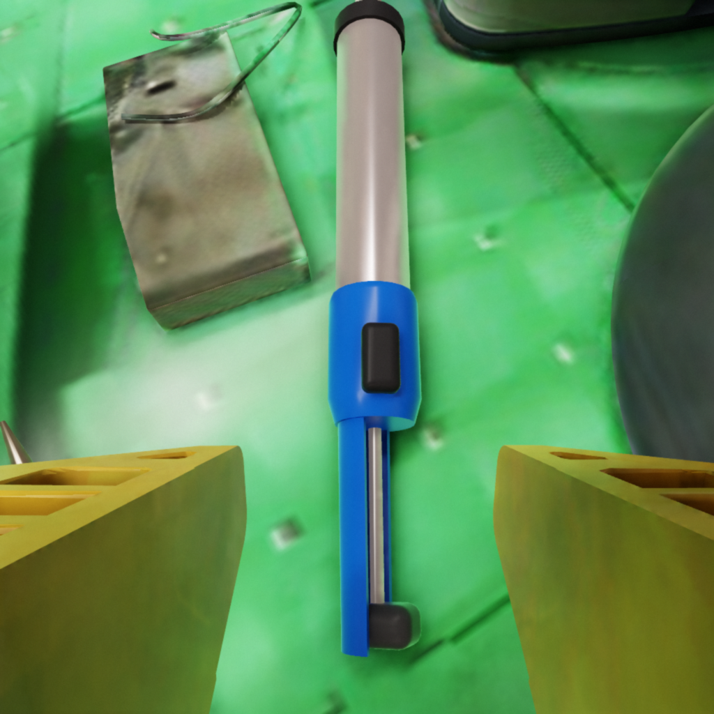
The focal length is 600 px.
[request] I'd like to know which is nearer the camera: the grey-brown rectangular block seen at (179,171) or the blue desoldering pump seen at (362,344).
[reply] The blue desoldering pump.
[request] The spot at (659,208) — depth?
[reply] 6.1 inches, roughly.
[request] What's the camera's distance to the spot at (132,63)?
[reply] About 7.0 inches from the camera.
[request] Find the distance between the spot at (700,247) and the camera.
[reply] The depth is 5.3 inches.
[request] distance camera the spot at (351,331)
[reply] It's roughly 5.7 inches from the lens.
